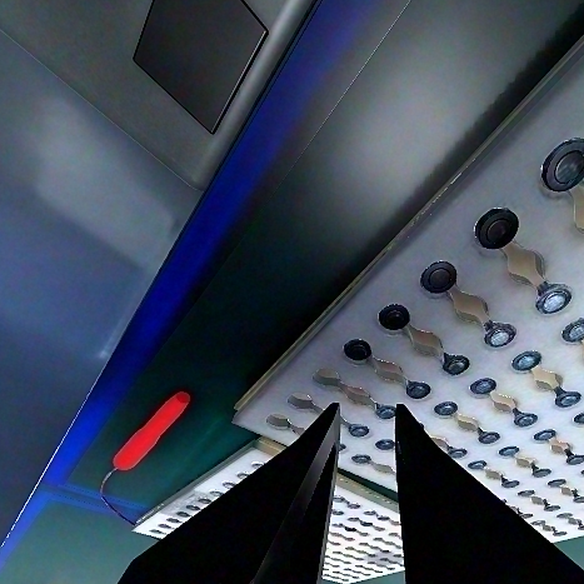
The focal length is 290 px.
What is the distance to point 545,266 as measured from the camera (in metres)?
0.081

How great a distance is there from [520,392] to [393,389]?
61 mm

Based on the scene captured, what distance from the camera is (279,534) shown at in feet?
0.142

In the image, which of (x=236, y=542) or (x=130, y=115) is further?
(x=130, y=115)

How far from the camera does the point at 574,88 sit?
6.5cm

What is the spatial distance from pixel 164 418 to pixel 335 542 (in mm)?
243

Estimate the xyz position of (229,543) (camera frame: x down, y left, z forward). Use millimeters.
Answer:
(40, 9, 42)

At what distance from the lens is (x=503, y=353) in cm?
9.9

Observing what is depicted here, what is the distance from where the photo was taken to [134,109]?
735 millimetres

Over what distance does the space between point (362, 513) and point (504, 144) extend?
0.288 m

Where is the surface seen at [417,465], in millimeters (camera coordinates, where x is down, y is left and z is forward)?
(41, -30, 54)

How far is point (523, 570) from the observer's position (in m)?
0.025

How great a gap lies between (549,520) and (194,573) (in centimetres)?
29.0

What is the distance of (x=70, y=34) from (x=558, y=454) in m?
0.910

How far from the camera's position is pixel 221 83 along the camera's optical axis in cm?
65.9

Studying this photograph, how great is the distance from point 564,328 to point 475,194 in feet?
0.220

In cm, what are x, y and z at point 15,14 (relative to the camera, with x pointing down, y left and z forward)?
(-41.7, 40.1, 72.2)

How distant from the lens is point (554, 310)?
0.086 meters

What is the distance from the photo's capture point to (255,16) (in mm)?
601
